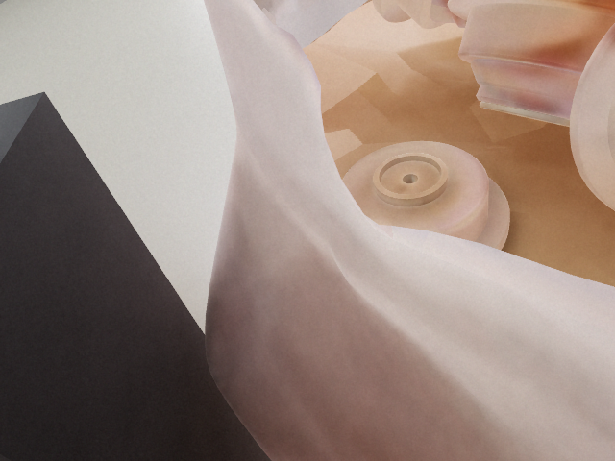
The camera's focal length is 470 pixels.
**Estimate the distance between the camera and the point at x=31, y=364. (Unit: cm)**
Its depth is about 15.3 cm.

**Estimate the distance between the camera and the point at x=135, y=232. (Unit: cm)**
Its depth is about 26.1 cm.

**Estimate the distance between the camera and the point at x=186, y=346. (Unit: cm)**
Its depth is about 29.4 cm.

**Estimate the distance between the camera and the point at x=1, y=315. (Unit: cm)**
Its depth is about 14.6 cm.

**Estimate the distance between the camera and the point at x=280, y=203. (Unit: cm)**
Its depth is about 16.2 cm.

**Estimate the distance between the camera and the point at x=118, y=386. (Unit: cm)**
Its depth is about 20.3 cm.

